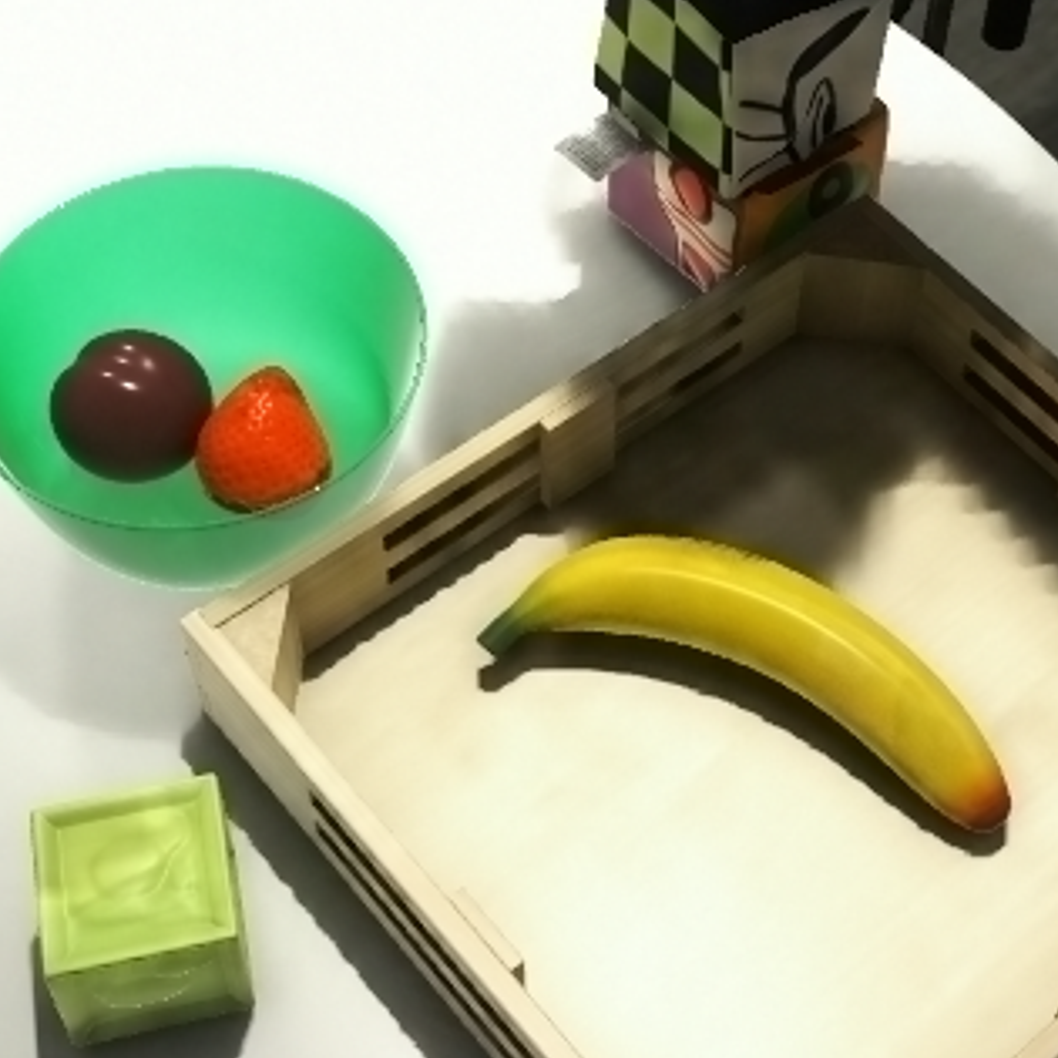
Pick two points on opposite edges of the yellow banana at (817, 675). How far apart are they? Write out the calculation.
Actual span ≈ 15.8 cm
Endpoints: (538, 574), (983, 736)
Span in the image = sqrt((983 - 538)^2 + (736 - 574)^2) = 474 px
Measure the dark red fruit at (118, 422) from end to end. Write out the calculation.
Actual span ≈ 5.3 cm
Endpoints: (77, 464), (189, 352)
Span in the image = sqrt((189 - 77)^2 + (464 - 352)^2) = 158 px
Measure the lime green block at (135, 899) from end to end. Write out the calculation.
Actual span ≈ 7.4 cm
Endpoints: (114, 793), (161, 1027)
Span in the image = sqrt((161 - 114)^2 + (1027 - 793)^2) = 239 px
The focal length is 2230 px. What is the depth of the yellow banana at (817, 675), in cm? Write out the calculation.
Distance from the camera = focal length * actual span / span in the image = 2230 * 15.8 / 474 = 74.3 cm
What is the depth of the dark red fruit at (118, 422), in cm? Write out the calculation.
Distance from the camera = focal length * actual span / span in the image = 2230 * 5.3 / 158 = 74.8 cm
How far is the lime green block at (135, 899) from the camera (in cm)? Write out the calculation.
Distance from the camera = focal length * actual span / span in the image = 2230 * 7.4 / 239 = 69.0 cm
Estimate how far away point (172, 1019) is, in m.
0.673
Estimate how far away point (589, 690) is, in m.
0.754
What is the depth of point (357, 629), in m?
0.760
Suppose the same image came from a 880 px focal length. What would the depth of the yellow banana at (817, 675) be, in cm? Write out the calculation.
Distance from the camera = focal length * actual span / span in the image = 880 * 15.8 / 474 = 29.3 cm
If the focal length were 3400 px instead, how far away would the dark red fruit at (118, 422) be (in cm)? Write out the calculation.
Distance from the camera = focal length * actual span / span in the image = 3400 * 5.3 / 158 = 114.1 cm
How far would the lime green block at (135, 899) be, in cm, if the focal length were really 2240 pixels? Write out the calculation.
Distance from the camera = focal length * actual span / span in the image = 2240 * 7.4 / 239 = 69.4 cm
